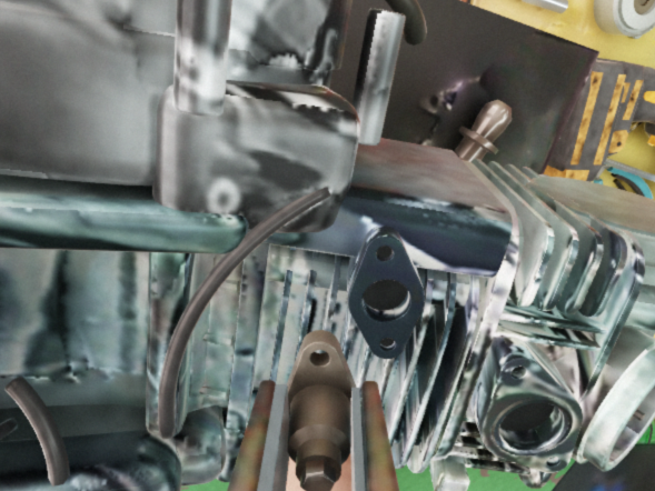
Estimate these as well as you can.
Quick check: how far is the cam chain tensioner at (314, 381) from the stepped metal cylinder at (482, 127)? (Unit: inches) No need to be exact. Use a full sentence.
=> The real-world distance between the cam chain tensioner at (314, 381) and the stepped metal cylinder at (482, 127) is approximately 11in.
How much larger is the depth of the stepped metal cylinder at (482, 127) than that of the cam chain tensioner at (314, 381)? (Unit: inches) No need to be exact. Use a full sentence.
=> The depth gap between the cam chain tensioner at (314, 381) and the farther stepped metal cylinder at (482, 127) is 8in.
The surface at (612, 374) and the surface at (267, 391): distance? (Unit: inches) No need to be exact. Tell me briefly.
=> Straight-line distance, the surface at (612, 374) to the surface at (267, 391): 5in.
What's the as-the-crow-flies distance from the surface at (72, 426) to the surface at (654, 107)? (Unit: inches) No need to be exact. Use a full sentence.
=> The real-world distance between the surface at (72, 426) and the surface at (654, 107) is approximately 24in.
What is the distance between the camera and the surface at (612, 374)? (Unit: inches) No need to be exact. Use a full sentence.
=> The distance from the camera to the surface at (612, 374) is 7in.
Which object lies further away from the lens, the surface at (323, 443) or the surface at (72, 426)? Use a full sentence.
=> Comparing how far the surface at (323, 443) and the surface at (72, 426) are from the camera, the farther is the surface at (72, 426).
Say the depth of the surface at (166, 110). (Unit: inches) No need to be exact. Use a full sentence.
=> The photo places the surface at (166, 110) at a depth of 5in.
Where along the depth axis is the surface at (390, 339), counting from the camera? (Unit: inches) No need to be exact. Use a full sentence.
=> Seen from the camera, the surface at (390, 339) lies at a depth of 7in.
